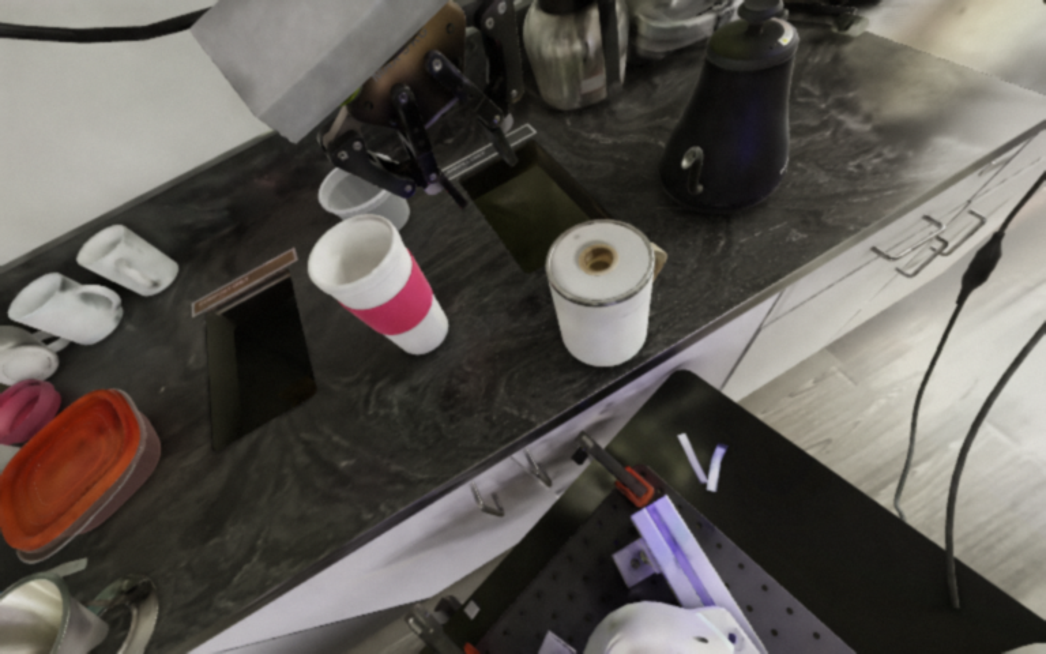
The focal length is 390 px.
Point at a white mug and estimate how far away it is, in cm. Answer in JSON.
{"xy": [76, 314], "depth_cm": 58.2}
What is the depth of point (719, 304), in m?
0.434
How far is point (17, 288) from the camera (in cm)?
61.8
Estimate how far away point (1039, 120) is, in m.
0.463
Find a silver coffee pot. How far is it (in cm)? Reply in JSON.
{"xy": [560, 48], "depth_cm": 57.0}
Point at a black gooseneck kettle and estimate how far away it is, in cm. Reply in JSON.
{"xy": [723, 151], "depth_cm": 43.3}
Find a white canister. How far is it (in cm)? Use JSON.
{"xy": [604, 329], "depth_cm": 35.0}
